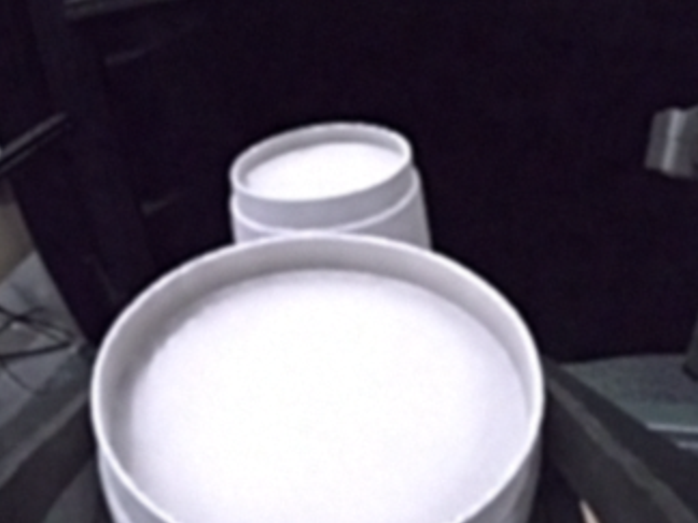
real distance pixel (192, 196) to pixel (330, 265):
5.9 ft
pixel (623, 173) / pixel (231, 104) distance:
3.8 ft
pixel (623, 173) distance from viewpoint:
4.8 ft
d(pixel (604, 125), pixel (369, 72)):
2.1 ft
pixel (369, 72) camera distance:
5.1 ft
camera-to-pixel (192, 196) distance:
5.9 ft
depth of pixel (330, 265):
0.3 ft
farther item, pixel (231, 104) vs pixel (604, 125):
Pixel (231, 104)
